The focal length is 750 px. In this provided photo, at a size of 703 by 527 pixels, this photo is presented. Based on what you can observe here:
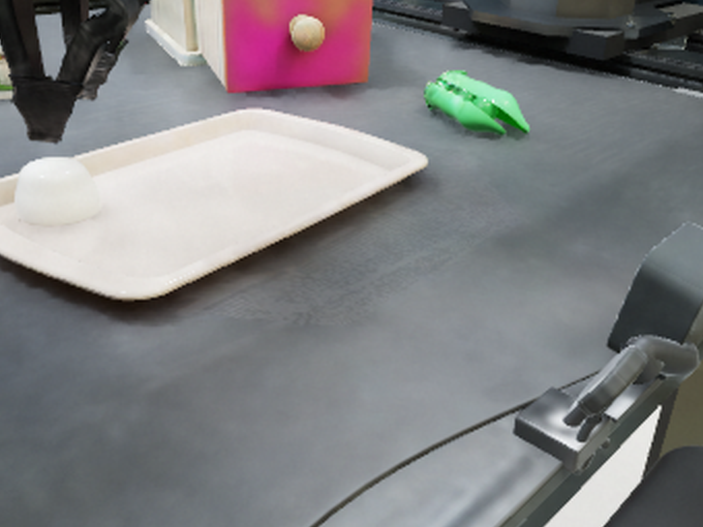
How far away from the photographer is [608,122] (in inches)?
21.80

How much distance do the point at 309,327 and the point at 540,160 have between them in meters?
0.243

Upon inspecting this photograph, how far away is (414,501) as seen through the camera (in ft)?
0.723

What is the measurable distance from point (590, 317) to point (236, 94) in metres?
0.364

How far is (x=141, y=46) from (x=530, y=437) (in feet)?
1.927

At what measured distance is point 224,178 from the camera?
0.423 m

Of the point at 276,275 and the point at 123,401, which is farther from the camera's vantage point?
the point at 276,275

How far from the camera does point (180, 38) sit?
661 millimetres

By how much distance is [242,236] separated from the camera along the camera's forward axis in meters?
0.363

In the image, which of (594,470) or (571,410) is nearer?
(571,410)

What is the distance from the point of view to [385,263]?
1.143 ft

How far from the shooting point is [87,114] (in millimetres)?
527

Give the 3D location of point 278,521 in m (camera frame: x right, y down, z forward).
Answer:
(-0.020, 0.072, 0.211)

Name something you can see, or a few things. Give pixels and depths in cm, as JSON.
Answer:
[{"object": "off-white tray", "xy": [261, 166], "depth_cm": 44.2}]

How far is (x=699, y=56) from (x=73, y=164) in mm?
669

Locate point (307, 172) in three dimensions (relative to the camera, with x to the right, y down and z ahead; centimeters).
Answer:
(-2.5, -5.2, 43.6)

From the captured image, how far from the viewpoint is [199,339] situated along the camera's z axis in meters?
0.291
